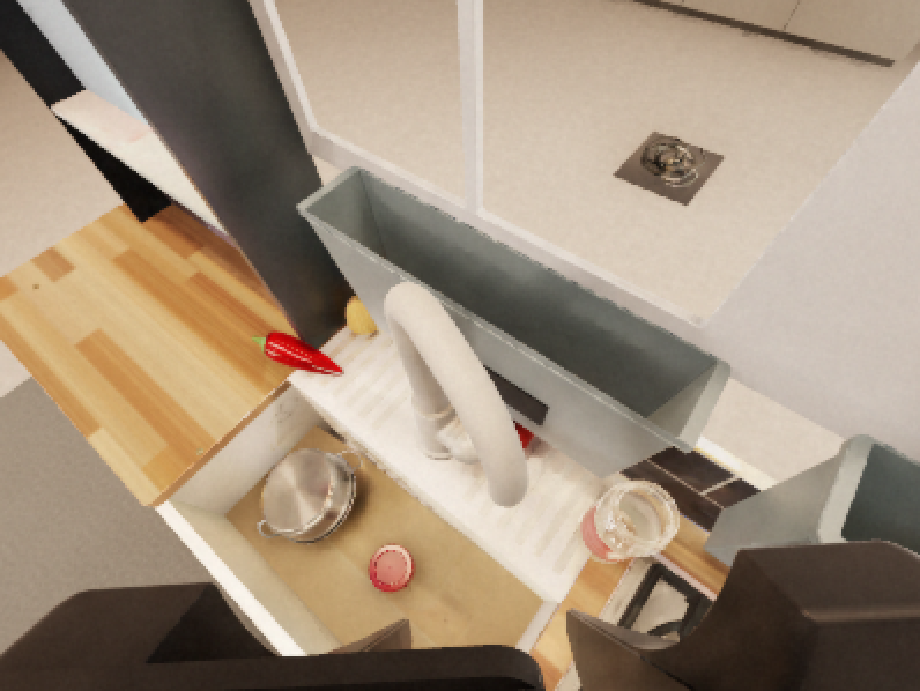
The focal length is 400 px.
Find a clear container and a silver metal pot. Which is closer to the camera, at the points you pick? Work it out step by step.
Clear container: at (639, 511), depth ≈ 29.2 cm
Silver metal pot: at (324, 484), depth ≈ 39.8 cm
Depths: 29.2 < 39.8
Closer to the camera: clear container
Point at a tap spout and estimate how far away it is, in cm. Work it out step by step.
Location: (412, 317)
Edges: (388, 293), (524, 497)
Apparent size = √((524 − 388)² + (497 − 293)²) = 245 px
Real size ≈ 10.1 cm
Distance from the camera = focal length × real size ÷ apparent size = 400 × 10.1 ÷ 245 = 16.5 cm
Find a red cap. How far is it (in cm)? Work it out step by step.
Location: (398, 569)
Edges: (370, 561), (413, 575)
Apparent size = √((413 − 370)² + (575 − 561)²) = 45 px
Real size ≈ 4.6 cm
Distance from the camera = focal length × real size ÷ apparent size = 400 × 4.6 ÷ 45 = 40.9 cm
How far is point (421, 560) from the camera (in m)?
0.408
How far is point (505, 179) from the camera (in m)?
1.337
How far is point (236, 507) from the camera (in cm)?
44.5
